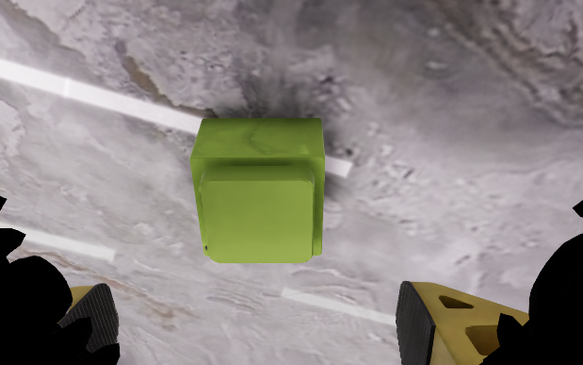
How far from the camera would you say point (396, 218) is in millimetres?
152

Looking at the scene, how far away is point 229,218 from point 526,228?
0.094m

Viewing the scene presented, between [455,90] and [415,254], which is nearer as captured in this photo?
[455,90]

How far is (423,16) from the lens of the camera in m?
0.116

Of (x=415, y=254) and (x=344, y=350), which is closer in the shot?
(x=415, y=254)

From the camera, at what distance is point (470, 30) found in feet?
0.388

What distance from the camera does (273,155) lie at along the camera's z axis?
116 mm

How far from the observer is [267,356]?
191mm

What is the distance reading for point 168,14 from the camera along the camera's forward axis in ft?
0.382

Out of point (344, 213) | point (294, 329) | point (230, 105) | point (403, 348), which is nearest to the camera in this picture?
point (403, 348)

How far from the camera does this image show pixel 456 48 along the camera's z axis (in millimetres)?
121

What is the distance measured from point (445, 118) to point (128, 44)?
82 mm

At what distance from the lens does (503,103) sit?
0.424 ft

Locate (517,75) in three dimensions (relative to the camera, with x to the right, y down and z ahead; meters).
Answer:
(0.057, -0.027, 0.125)

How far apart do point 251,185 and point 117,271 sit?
76 mm

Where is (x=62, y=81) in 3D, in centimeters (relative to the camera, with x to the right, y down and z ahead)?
(-5.8, -2.5, 12.6)

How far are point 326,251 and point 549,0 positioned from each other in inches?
3.61

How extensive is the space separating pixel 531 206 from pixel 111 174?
12.3 cm

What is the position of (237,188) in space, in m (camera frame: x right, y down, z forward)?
(-0.012, 0.001, 0.114)

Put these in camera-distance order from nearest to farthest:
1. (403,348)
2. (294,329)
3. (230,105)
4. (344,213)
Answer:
(403,348) → (230,105) → (344,213) → (294,329)

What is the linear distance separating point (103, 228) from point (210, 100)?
0.057 m

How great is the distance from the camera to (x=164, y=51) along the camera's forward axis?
0.121 m

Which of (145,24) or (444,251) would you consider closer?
(145,24)
